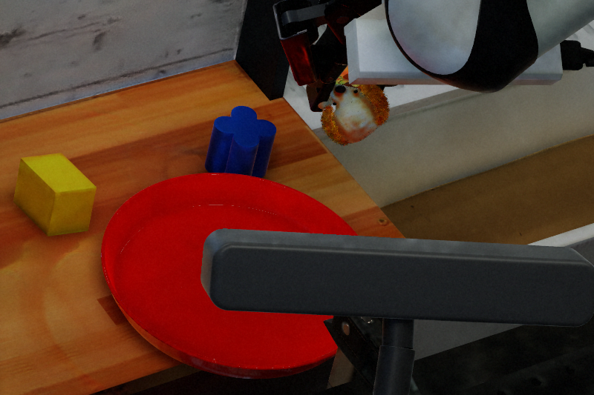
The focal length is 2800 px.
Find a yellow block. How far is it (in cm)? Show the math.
Location: (59, 186)
Edges: (47, 235), (61, 153)
Size in the image = √((61 − 47)² + (235 − 153)²) = 83 px
Real size ≈ 5.5 cm
Distance = focal length × real size ÷ size in the image = 2800 × 5.5 ÷ 83 = 185.5 cm
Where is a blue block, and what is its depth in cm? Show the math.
Location: (240, 143)
Edges: (211, 135), (271, 149)
Size in the image = √((271 − 211)² + (149 − 135)²) = 62 px
Real size ≈ 4.3 cm
Distance = focal length × real size ÷ size in the image = 2800 × 4.3 ÷ 62 = 194.2 cm
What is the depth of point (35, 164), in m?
1.82
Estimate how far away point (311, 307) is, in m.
1.22
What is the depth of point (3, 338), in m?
1.75
